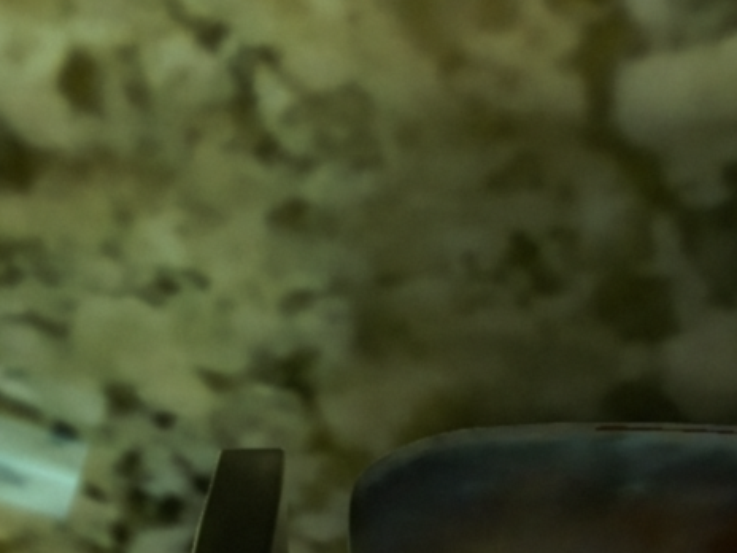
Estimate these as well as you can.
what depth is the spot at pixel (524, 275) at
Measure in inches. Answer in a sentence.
The image puts the spot at pixel (524, 275) at a depth of 6.6 inches.
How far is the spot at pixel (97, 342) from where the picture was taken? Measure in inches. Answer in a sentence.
From the lens, the spot at pixel (97, 342) is about 6.8 inches away.
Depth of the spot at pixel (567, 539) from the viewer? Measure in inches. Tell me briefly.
The spot at pixel (567, 539) sits 6.3 inches from the camera.
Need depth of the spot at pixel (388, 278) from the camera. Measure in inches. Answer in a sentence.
The camera sees the spot at pixel (388, 278) at a depth of 6.6 inches.
